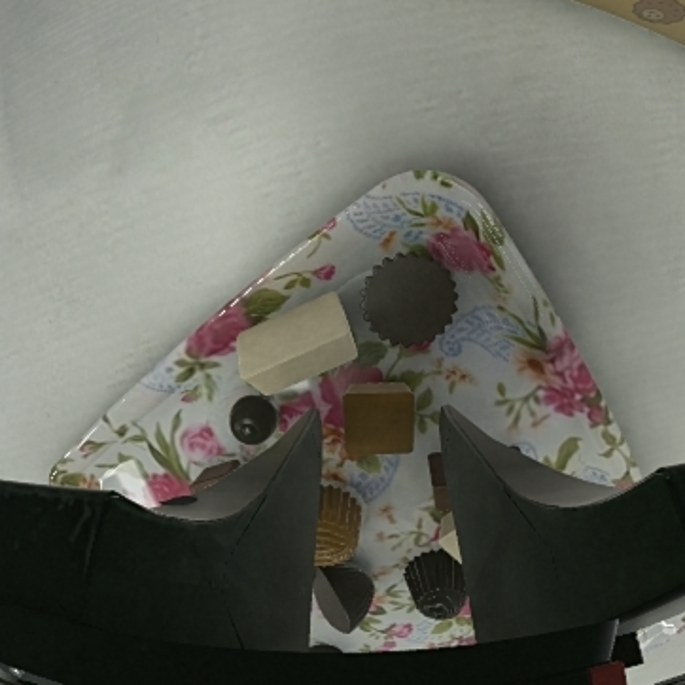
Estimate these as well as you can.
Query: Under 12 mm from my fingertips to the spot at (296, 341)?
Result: No
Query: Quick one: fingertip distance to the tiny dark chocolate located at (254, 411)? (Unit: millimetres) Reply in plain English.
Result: Distance from the fingertips to the tiny dark chocolate located at (254, 411): 43 mm.
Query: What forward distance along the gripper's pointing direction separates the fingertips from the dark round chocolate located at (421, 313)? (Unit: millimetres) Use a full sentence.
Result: Counting only the direction the gripper points, the dark round chocolate located at (421, 313) is ahead of the jaw tips by 18 mm.
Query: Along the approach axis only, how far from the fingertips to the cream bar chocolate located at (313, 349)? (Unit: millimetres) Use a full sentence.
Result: For the fingertips to be even with the cream bar chocolate located at (313, 349), the arm must advance 7 mm.
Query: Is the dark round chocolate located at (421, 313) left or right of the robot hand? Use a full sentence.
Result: The dark round chocolate located at (421, 313) is positioned to the gripper's right.
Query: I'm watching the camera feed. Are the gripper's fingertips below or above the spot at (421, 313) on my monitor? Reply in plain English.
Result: In the picture, the gripper's fingertips are below the spot at (421, 313).
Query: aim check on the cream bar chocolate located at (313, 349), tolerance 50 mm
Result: Yes
